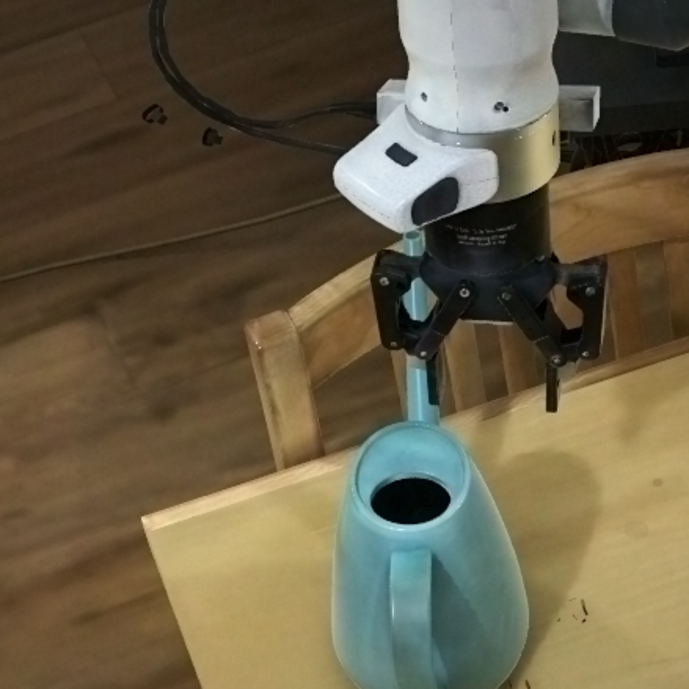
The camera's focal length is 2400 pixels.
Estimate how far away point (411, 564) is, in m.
1.53
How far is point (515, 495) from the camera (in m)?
1.76
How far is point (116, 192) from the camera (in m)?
3.16
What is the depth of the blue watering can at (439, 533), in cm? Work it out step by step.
Actual size ≈ 11.6 cm
Opposite edges: (334, 533), (508, 533)
Size in pixels = 508 - 334 = 174 px
Distance from the camera = focal length · actual size / size in pixels = 2400 · 11.6 / 174 = 160.0 cm
